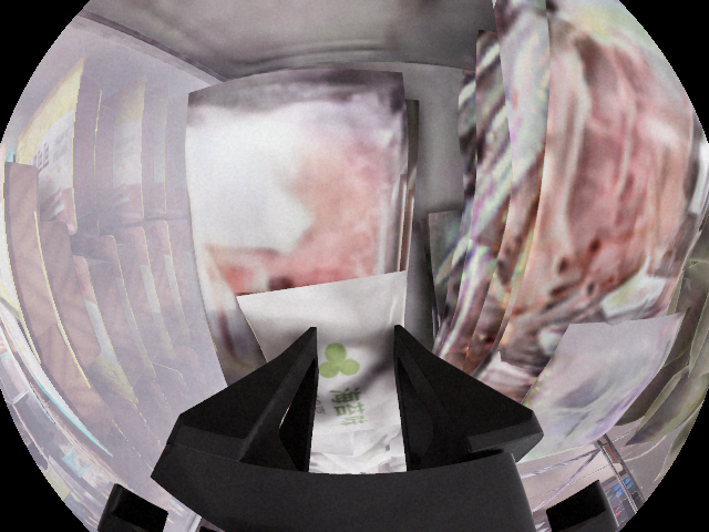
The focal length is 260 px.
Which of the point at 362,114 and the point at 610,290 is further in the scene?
the point at 362,114

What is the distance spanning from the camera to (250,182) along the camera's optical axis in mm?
102

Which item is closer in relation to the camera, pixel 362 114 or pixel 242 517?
pixel 242 517

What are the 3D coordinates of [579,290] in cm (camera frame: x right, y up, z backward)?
(7.8, -0.9, -6.5)

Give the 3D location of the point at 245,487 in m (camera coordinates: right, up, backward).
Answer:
(-0.019, -0.038, -0.030)

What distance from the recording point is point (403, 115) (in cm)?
9.7

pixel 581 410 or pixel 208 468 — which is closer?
pixel 208 468

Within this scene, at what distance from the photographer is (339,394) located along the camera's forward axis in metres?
0.115

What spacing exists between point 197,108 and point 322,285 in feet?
0.353

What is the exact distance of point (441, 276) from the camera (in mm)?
130

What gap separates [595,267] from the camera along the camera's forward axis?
0.195 feet

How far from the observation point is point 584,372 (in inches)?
2.78

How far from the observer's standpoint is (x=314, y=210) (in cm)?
10.3

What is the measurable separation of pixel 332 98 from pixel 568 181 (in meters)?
0.095

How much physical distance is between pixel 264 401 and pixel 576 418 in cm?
14.8

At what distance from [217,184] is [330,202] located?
0.054 m

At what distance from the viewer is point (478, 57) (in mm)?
68
